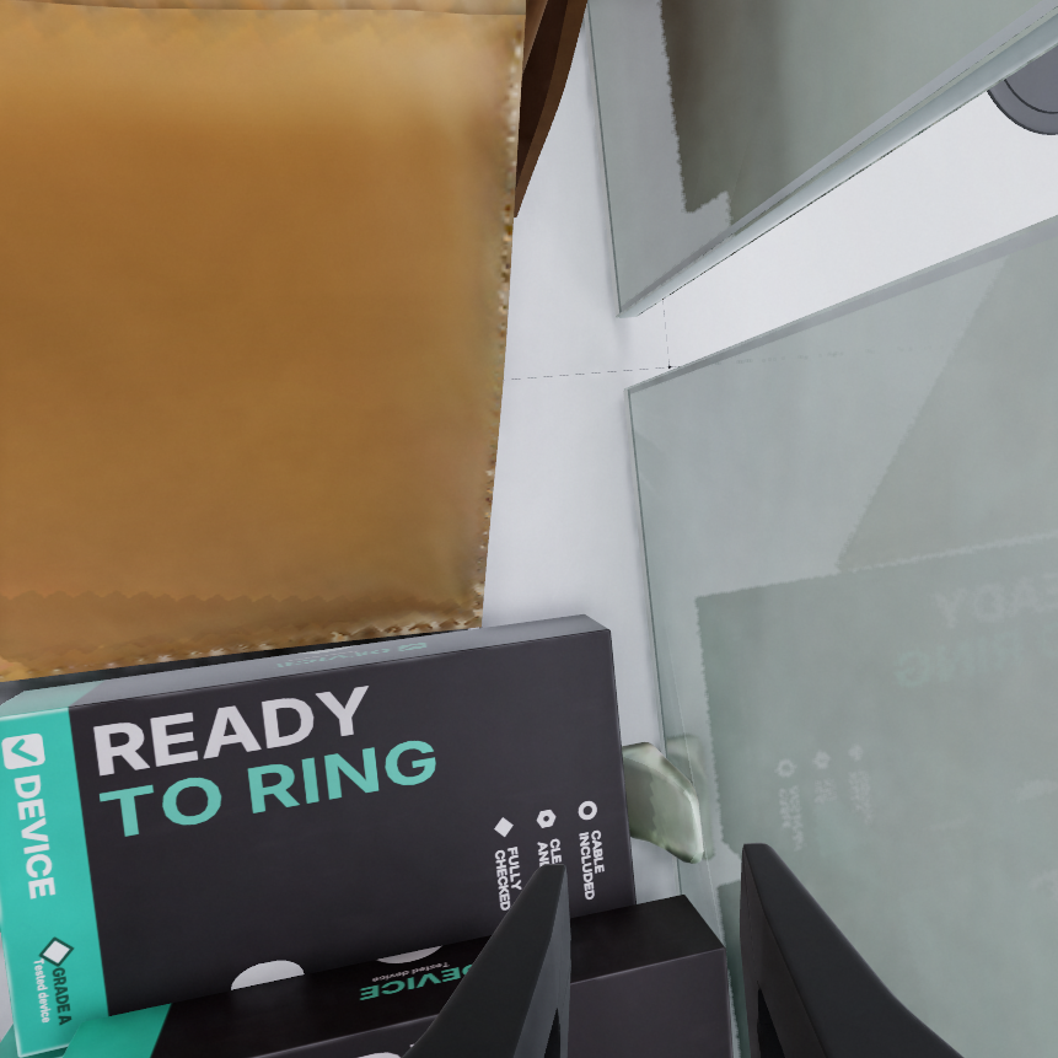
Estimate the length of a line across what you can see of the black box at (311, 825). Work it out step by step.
True span ≈ 10.5 cm
Endpoints: (288, 655), (331, 969)
Apparent span = √((331 - 288)² + (969 - 655)²) = 317 px
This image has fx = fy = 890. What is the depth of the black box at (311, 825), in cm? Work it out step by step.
Depth = focal length · true span / apparent span = 890 · 10.5 / 317 = 29.5 cm
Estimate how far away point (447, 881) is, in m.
0.30
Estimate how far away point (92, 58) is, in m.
0.14
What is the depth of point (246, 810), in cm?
28.4
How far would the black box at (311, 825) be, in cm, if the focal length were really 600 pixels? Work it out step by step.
Depth = focal length · true span / apparent span = 600 · 10.5 / 317 = 19.9 cm
